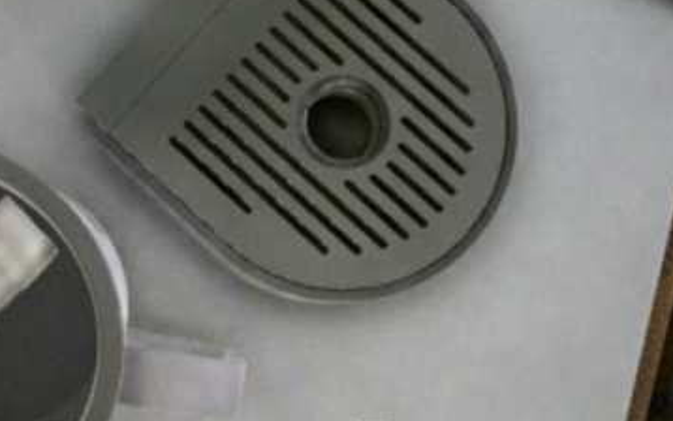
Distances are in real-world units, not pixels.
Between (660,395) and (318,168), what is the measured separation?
0.189 metres

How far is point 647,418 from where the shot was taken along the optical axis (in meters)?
0.379

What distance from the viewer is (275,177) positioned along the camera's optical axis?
28.3 centimetres

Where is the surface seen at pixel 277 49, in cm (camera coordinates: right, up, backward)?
(-1.8, 4.8, -27.4)

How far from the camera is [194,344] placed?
261mm

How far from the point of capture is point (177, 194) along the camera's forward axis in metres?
0.264

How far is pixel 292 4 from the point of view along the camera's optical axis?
0.277 metres

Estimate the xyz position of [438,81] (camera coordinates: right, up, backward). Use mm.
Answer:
(29, 38, -282)

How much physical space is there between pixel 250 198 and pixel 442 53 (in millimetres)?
72

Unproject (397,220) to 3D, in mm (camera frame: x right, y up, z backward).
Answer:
(17, -3, -274)

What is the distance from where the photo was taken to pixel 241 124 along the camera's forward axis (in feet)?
0.885

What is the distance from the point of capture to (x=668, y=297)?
35.6 centimetres

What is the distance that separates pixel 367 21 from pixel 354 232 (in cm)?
6.3

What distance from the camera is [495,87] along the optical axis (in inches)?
11.21

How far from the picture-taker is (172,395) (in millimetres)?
196

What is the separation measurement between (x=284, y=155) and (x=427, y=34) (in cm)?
5.5
